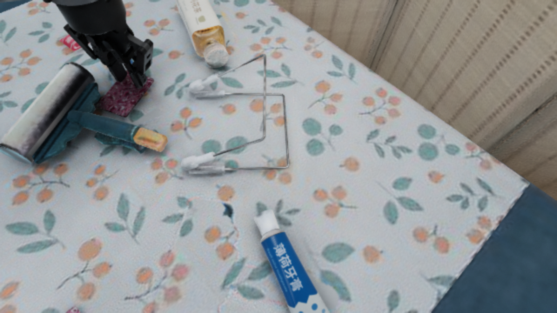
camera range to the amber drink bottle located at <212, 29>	54.9 cm
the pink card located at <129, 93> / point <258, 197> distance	28.7 cm
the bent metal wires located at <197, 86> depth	52.3 cm
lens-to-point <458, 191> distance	47.0 cm
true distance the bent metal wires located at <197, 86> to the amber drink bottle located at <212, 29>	10.8 cm
